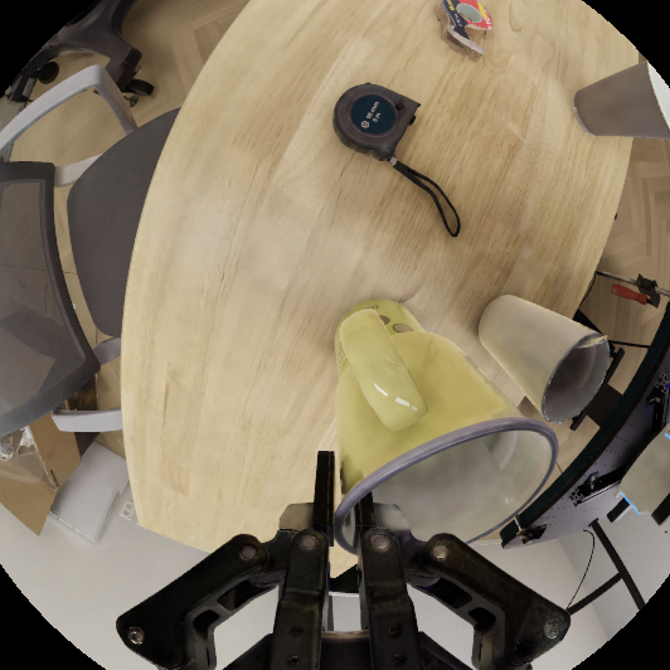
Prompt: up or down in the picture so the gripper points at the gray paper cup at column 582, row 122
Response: Up.

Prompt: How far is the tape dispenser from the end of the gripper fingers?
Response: Approximately 36.6 centimetres.

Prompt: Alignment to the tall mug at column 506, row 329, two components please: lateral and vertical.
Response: 15.1 centimetres right, then 1.3 centimetres up.

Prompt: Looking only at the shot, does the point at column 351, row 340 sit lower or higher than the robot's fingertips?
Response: Higher.

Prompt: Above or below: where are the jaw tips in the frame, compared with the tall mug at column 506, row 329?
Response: Below.

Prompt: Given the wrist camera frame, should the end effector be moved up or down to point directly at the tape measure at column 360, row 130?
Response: Up.

